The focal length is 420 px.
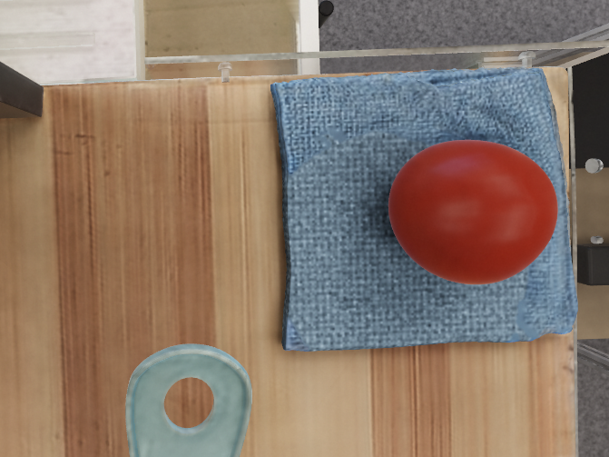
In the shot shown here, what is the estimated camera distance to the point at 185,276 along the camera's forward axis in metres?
0.16

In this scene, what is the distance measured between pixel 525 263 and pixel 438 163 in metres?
0.04

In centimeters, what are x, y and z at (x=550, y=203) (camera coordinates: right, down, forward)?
(6.3, -0.8, 13.6)

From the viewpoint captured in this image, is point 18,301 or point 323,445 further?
point 323,445

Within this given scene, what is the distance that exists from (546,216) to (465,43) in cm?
79.6

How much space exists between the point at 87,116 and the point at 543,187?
149 millimetres

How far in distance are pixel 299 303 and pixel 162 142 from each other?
8.0cm

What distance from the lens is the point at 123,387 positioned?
15.9 cm

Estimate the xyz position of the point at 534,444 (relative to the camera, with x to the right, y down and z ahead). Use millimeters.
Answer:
(83, 82, 203)

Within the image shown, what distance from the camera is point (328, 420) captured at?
18.1cm

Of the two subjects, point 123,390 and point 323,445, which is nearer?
point 123,390

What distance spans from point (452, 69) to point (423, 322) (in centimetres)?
9.6

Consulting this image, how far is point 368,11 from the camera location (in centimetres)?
77.6

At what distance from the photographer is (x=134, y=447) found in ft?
0.31

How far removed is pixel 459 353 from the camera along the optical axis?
0.627 ft

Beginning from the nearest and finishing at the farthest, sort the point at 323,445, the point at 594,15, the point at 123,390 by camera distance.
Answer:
the point at 123,390
the point at 323,445
the point at 594,15

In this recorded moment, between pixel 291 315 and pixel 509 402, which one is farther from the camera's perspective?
pixel 509 402

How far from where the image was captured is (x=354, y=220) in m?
0.17

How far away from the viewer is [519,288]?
0.611 ft

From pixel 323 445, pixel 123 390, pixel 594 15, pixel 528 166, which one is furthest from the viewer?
pixel 594 15

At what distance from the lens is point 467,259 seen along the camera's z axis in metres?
0.14

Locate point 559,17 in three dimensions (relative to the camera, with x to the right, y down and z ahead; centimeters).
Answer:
(43.4, -38.6, 86.5)

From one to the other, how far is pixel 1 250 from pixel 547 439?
0.23 metres
